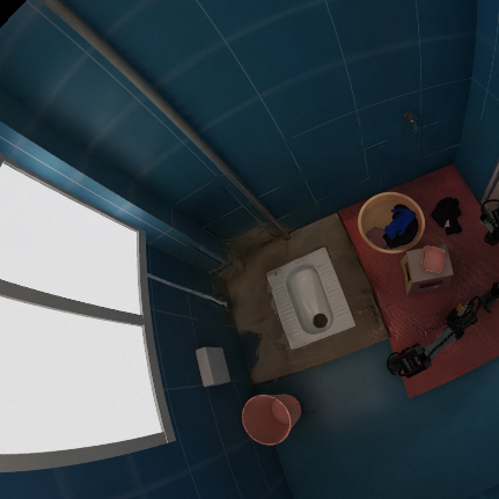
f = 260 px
**the metal pipe @ (141, 83) or the pink waste bin nearer to camera**
the metal pipe

**How far do you reckon the pink waste bin @ (273, 411) is from the black cloth @ (442, 218)? Round it.**
1.5 meters

**Find the true width of the white squat toilet @ (296, 298). Round it.**
0.4 meters

